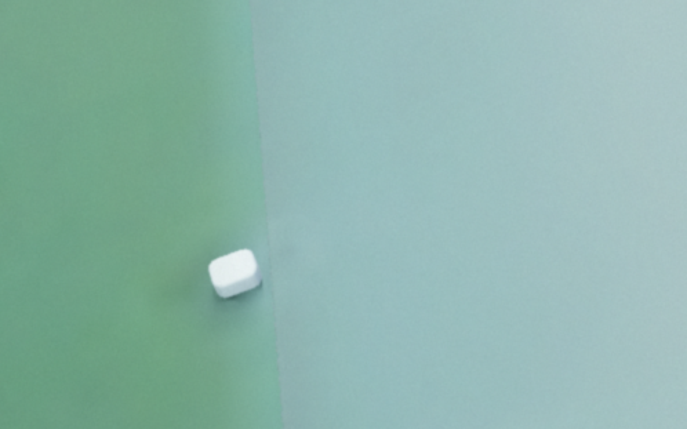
Work out how far the point at (x=584, y=142) is from the camera's viewpoint.
27.3 cm

Distance of the small white block @ (x=243, y=268) from the lens?
27.4 cm

So how far away from us is the point at (x=524, y=282) in this picture?
26.0 cm

Need depth of the point at (x=661, y=151) from the camera.
26.8 cm

depth from camera for the point at (x=618, y=95)
27.7 cm

Depth of the point at (x=208, y=102) from the viewer?
30.2 cm

What's the camera depth reading for the point at (x=98, y=425)?
26.7 cm

Can you measure the small white block @ (x=243, y=268) to the point at (x=208, y=102)?
4.0 cm

